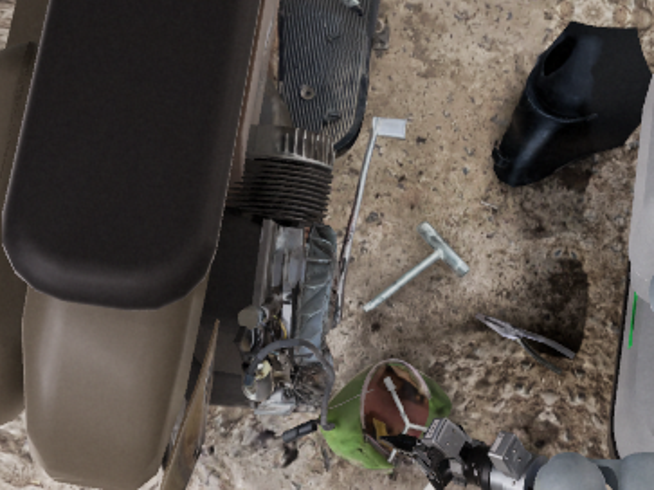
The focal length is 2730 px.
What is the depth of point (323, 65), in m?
4.200
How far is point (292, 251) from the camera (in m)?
3.886
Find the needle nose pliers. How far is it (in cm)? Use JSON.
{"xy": [510, 328], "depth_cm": 427.7}
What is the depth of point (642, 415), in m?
3.959
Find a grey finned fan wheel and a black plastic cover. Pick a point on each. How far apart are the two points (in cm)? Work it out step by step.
Grey finned fan wheel: pixel (312, 299), depth ≈ 386.6 cm
Black plastic cover: pixel (597, 85), depth ≈ 435.6 cm
Offset across the image ≈ 59.8 cm
Depth offset = 435.6 - 386.6 = 49.0 cm
Distance = √(offset across the image² + depth offset²) = √(59.8² + 49.0²) = 77.3 cm
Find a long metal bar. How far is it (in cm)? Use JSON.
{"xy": [377, 130], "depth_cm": 410.7}
